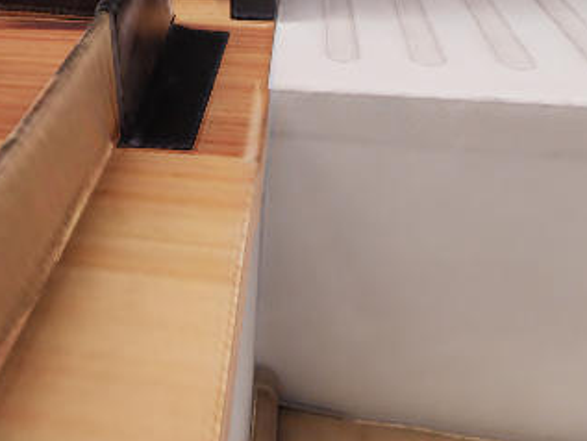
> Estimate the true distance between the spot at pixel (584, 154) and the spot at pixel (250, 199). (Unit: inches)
3
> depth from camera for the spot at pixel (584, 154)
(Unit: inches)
5
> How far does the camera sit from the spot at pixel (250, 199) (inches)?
4
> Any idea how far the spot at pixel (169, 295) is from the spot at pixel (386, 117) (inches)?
3
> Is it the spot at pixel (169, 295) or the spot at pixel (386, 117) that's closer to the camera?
spot at pixel (169, 295)
